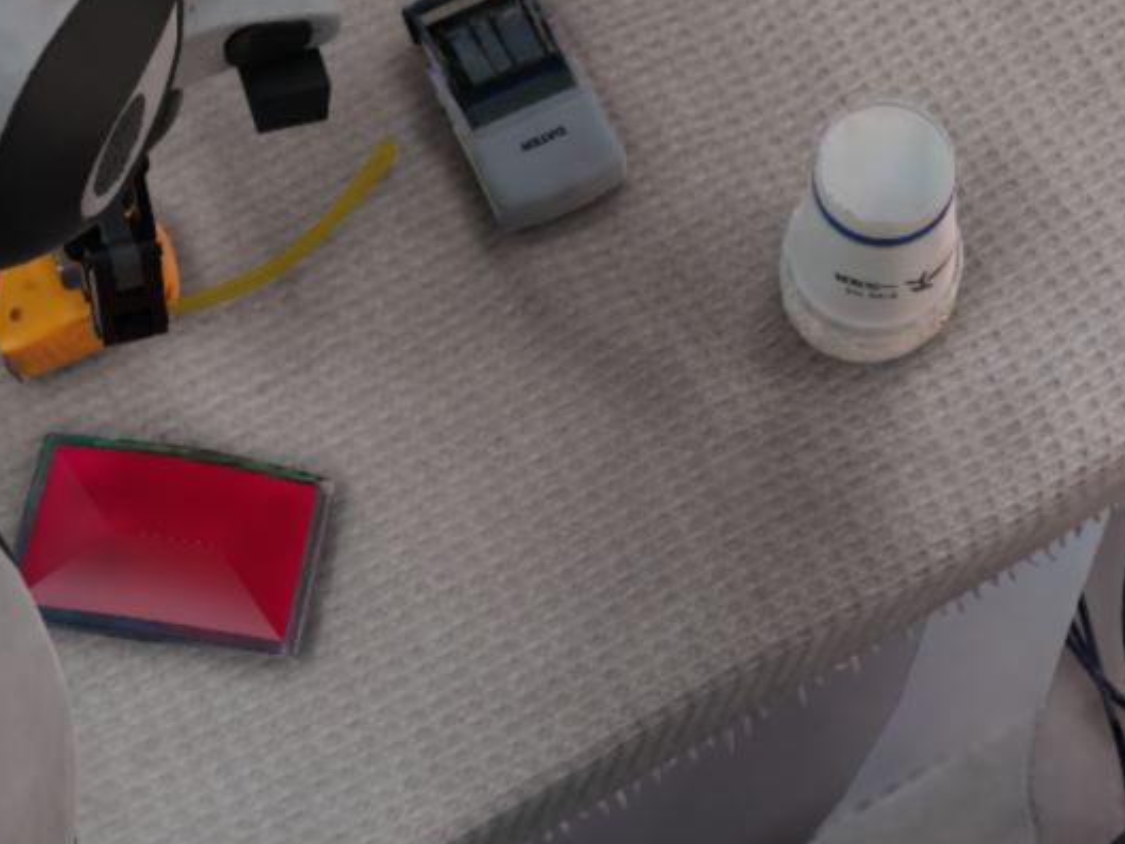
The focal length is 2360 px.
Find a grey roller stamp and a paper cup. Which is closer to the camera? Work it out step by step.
Grey roller stamp: pixel (516, 105), depth ≈ 99.7 cm
Paper cup: pixel (861, 229), depth ≈ 89.0 cm
Depths: 89.0 < 99.7
Closer: paper cup
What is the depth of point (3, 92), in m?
0.632
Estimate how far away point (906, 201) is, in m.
0.892
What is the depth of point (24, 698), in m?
0.313
